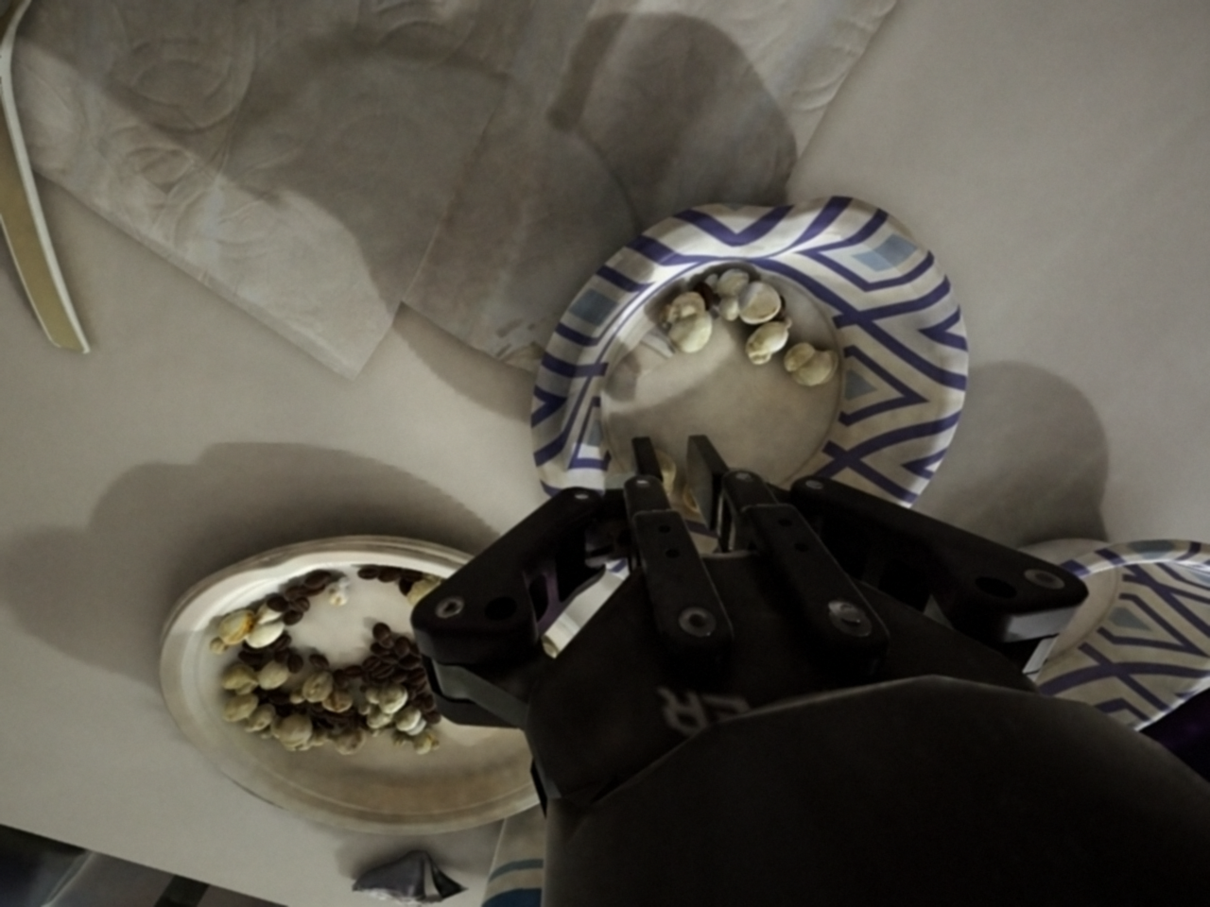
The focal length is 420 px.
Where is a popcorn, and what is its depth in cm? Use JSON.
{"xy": [684, 317], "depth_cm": 15.0}
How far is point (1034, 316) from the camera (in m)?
0.170
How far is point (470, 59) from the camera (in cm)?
12.8
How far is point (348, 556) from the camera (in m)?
0.177
